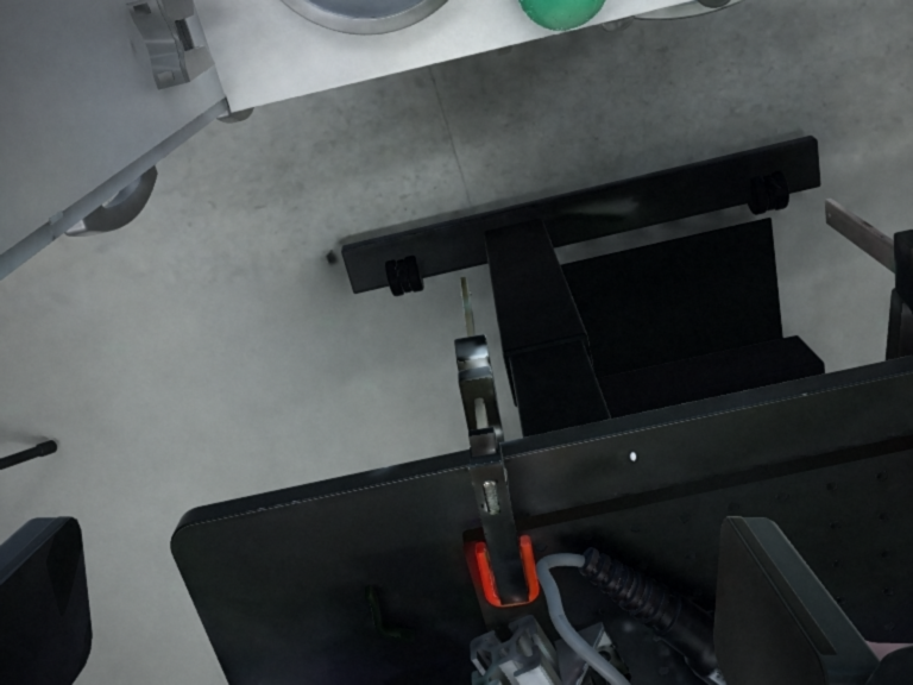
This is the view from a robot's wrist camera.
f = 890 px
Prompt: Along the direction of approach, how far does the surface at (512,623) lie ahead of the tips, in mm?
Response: Looks like 312 mm.

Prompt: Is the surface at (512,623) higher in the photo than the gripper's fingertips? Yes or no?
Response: No.

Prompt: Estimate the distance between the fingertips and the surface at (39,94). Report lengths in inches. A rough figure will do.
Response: 12 in, roughly.

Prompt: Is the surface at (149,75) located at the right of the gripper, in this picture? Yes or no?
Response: no

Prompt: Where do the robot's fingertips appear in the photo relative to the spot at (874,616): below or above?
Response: In the photo, the robot's fingertips are above the spot at (874,616).

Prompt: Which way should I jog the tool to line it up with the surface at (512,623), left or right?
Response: Should be right.

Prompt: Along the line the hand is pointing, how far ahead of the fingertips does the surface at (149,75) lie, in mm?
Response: 382 mm along the approach axis.

